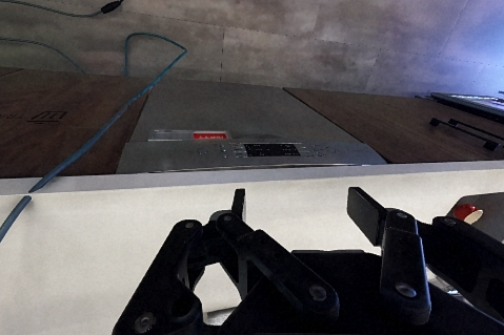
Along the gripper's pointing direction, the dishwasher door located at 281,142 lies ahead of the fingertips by 33.2 cm.
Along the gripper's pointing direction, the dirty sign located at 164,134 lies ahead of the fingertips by 30.0 cm.
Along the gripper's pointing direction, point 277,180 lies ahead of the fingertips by 21.5 cm.
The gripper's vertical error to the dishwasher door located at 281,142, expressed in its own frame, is 2.4 cm down.
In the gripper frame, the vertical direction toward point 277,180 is down.
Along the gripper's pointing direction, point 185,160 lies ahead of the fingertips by 22.6 cm.
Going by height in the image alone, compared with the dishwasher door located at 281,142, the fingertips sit lower.
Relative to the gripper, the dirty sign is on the left.
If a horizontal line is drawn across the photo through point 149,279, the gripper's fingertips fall above it.
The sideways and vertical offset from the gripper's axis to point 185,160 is 15.2 cm to the left and 3.8 cm down.
